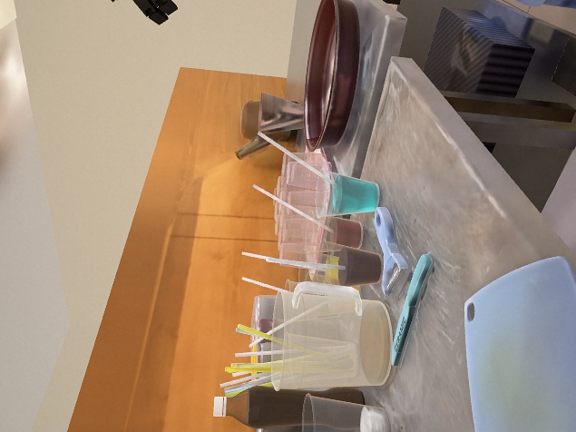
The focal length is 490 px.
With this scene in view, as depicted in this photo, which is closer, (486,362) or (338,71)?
(486,362)

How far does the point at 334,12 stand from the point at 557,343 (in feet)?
2.920

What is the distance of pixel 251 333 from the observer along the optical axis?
734mm

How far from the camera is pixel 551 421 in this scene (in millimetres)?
325

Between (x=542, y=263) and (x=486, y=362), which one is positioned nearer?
(x=542, y=263)

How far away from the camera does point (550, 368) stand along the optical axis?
330mm

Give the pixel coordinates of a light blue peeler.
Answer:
(382, 224)

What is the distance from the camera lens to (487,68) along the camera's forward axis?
101.2 cm

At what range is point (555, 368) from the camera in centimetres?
32.5

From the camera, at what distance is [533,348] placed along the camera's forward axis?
34.8cm

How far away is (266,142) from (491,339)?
1.202 metres

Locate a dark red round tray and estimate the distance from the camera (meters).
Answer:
(325,58), 1.141 meters

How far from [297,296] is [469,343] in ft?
0.766

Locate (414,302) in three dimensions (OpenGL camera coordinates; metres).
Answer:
(0.144, -0.099, -0.560)

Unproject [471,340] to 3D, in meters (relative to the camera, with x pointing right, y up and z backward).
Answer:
(0.161, -0.110, -0.433)

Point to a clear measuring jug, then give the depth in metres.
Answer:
(335,333), 0.617 metres

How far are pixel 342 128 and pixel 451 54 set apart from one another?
418mm

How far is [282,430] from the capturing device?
745 mm

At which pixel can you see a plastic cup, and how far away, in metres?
[361,192], 0.711 metres

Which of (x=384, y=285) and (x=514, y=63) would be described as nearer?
(x=384, y=285)

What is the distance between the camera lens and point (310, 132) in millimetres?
1124
